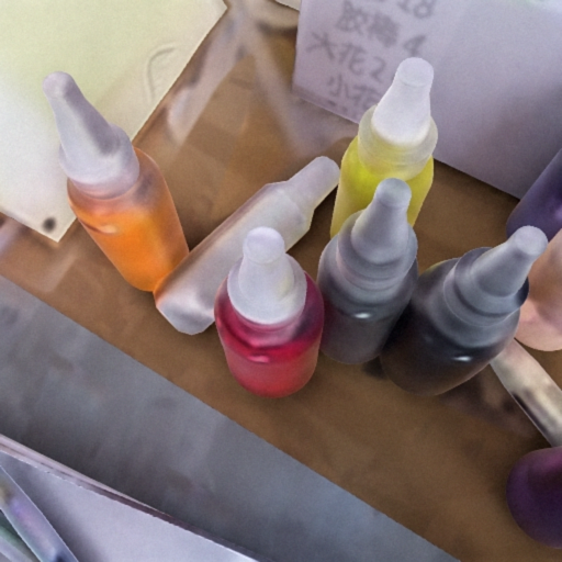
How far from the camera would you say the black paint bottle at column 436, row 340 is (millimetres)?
167 mm.
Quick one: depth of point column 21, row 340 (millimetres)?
228 mm.
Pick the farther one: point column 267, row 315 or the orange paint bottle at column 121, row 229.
The orange paint bottle at column 121, row 229.
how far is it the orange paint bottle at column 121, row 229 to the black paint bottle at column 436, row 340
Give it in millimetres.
103 mm.
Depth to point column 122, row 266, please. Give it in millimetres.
212 mm.
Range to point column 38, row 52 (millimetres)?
282 mm.
